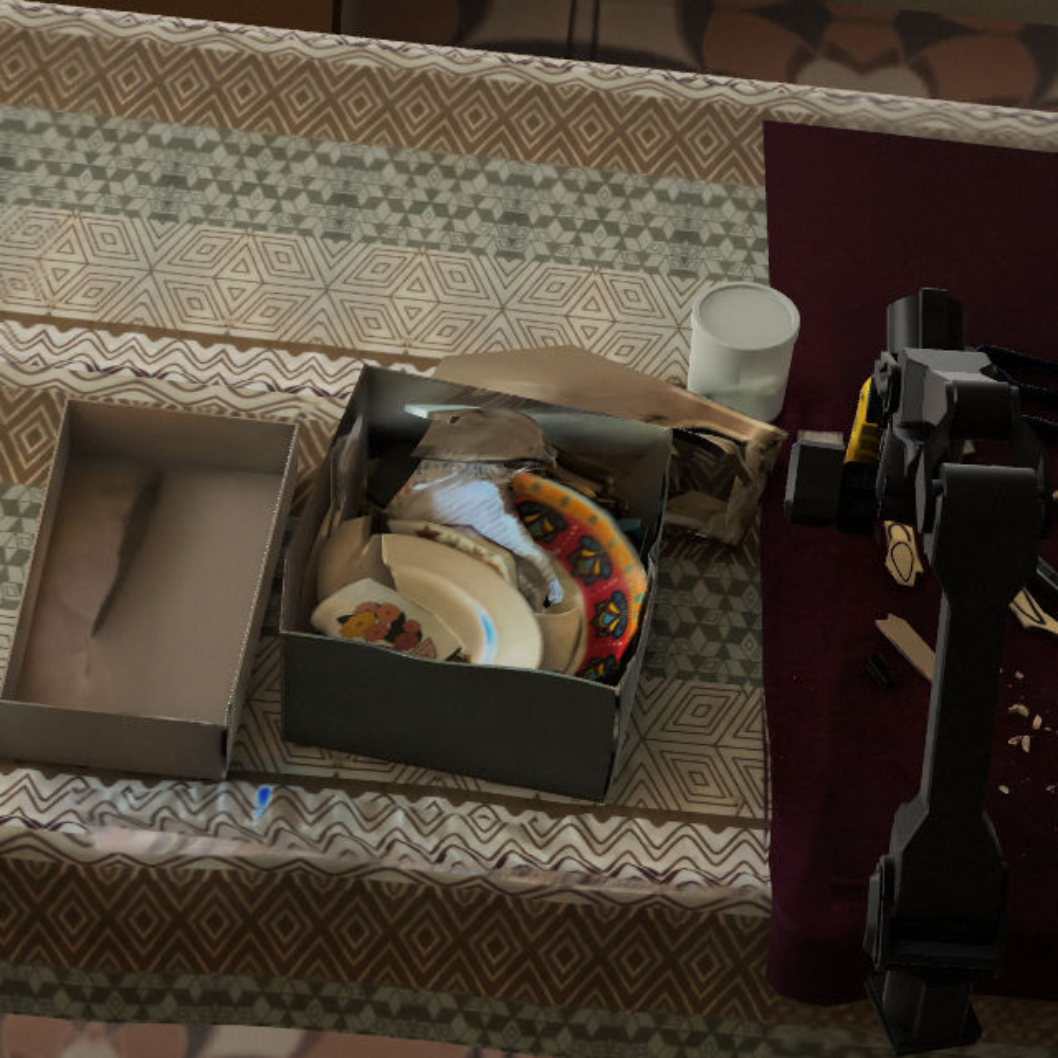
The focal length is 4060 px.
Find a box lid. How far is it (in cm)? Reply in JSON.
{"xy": [162, 622], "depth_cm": 299.0}
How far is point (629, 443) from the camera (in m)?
3.049
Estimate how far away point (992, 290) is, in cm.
336.5
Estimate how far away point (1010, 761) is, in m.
2.952
